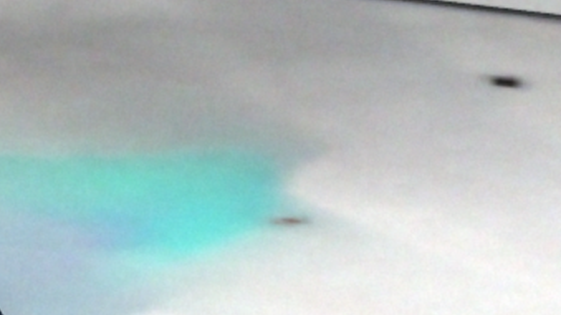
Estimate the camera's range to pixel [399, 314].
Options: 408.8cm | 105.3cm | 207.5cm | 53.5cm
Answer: 53.5cm
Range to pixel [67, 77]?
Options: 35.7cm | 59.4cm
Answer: 59.4cm
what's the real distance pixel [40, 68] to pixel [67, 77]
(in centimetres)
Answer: 0.4cm
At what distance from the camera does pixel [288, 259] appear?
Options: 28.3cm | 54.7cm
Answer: 54.7cm
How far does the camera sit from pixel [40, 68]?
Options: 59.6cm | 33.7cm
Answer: 59.6cm
